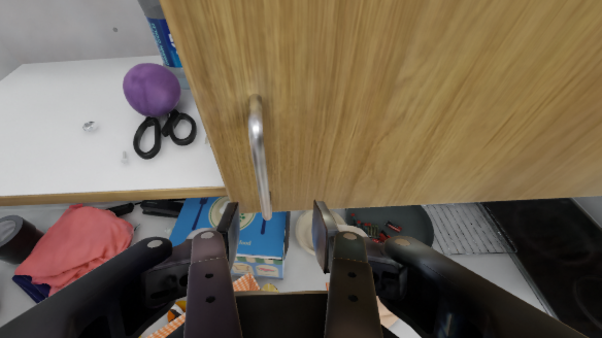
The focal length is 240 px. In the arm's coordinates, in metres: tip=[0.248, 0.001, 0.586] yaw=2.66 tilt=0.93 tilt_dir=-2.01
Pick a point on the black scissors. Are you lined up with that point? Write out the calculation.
Black scissors: at (177, 116)
Going straight down, the gripper lands at: (286, 331)
Gap right in the image ≈ -0.132 m
Gap up in the image ≈ 0.185 m
Image right, in the arm's axes = (cos(yaw), sin(yaw)) = (cos(2.66), sin(2.66)) = (-0.886, 0.463)
Image up, in the arm's axes = (-sin(yaw), cos(yaw)) = (-0.463, -0.886)
Move = gap right * image right + gap up * image up = -0.132 * (-0.886, 0.463) + 0.185 * (-0.463, -0.886) = (0.031, -0.225) m
Goal = tip + move = (0.248, 0.001) + (0.031, -0.225) = (0.279, -0.224) m
Length of the move = sqrt(0.031^2 + (-0.225)^2) = 0.227 m
Lined up (within 0.02 m)? 0.227 >= 0.02, so no
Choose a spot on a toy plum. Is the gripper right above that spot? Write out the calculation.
Toy plum: at (149, 83)
Going straight down, the gripper lands at: (286, 331)
Gap right in the image ≈ -0.150 m
Gap up in the image ≈ 0.189 m
Image right, in the arm's axes = (cos(yaw), sin(yaw)) = (cos(2.66), sin(2.66)) = (-0.886, 0.463)
Image up, in the arm's axes = (-sin(yaw), cos(yaw)) = (-0.463, -0.886)
Move = gap right * image right + gap up * image up = -0.150 * (-0.886, 0.463) + 0.189 * (-0.463, -0.886) = (0.045, -0.237) m
Goal = tip + move = (0.248, 0.001) + (0.045, -0.237) = (0.293, -0.236) m
Length of the move = sqrt(0.045^2 + (-0.237)^2) = 0.241 m
Lined up (within 0.02 m)? 0.241 >= 0.02, so no
